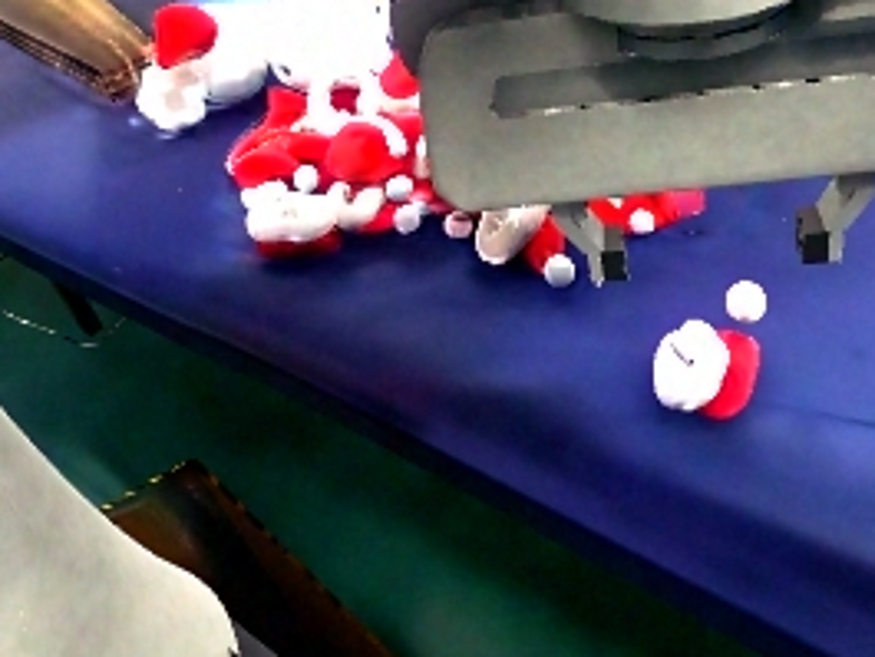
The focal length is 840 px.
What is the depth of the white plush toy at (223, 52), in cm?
65.5
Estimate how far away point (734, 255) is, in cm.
43.3
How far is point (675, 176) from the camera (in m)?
0.297
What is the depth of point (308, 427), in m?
1.339
